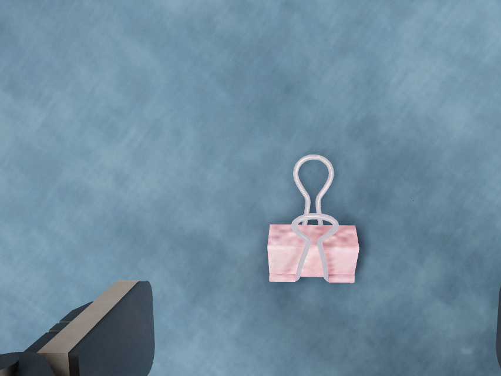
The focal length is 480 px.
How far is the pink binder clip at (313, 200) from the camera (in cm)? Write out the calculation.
Real size: about 4.5 cm
Edges: (313, 154), (313, 276)
Apparent size = 276 - 154 = 122 px
Depth = focal length * real size / apparent size = 480 * 4.5 / 122 = 17.7 cm
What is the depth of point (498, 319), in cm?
11.3
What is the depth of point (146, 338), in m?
0.109
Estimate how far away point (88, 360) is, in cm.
7.9
